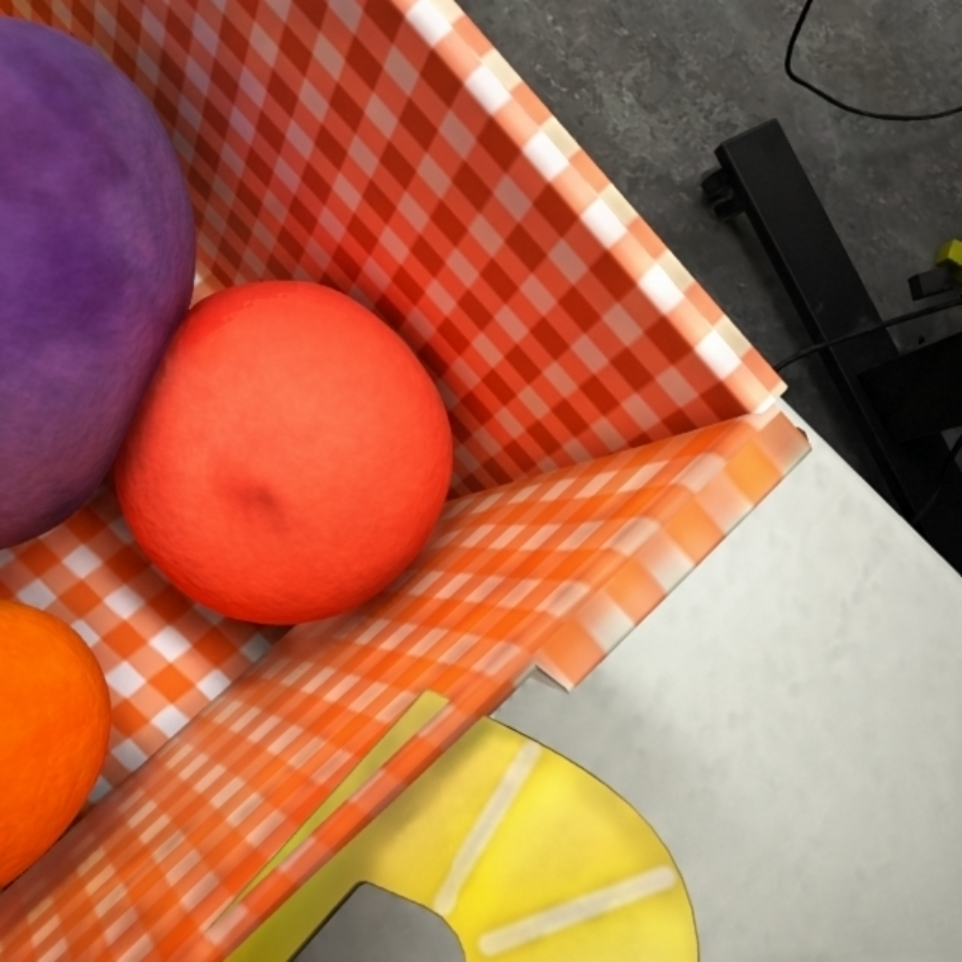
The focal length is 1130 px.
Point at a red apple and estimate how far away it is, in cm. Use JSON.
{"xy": [319, 465], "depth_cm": 16.8}
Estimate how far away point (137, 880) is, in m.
0.155
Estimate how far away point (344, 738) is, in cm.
14.6
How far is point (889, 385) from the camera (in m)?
1.075
